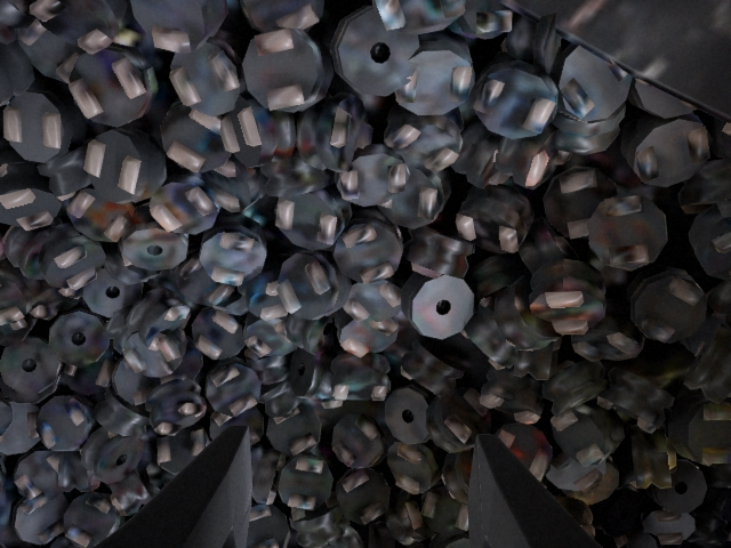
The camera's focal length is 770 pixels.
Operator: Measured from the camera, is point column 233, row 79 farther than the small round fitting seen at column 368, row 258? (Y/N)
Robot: N
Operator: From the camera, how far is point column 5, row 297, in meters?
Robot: 0.25 m
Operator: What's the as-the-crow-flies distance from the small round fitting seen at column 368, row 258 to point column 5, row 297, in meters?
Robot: 0.12 m
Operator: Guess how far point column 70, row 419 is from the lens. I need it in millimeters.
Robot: 282 mm
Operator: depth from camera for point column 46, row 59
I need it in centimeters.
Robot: 21 cm
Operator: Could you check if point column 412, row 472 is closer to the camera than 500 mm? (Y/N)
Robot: Y
